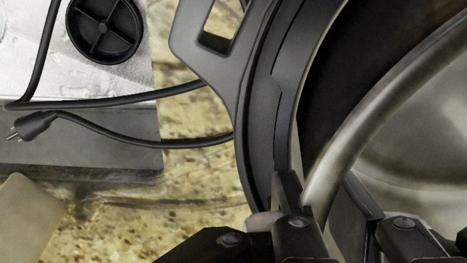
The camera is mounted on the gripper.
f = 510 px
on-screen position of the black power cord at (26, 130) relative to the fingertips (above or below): above
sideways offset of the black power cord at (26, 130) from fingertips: left 19.7 centimeters
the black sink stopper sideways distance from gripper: left 13.6 centimeters
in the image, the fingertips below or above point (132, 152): below
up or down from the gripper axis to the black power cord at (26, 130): down
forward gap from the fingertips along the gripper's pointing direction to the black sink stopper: 39.7 centimeters
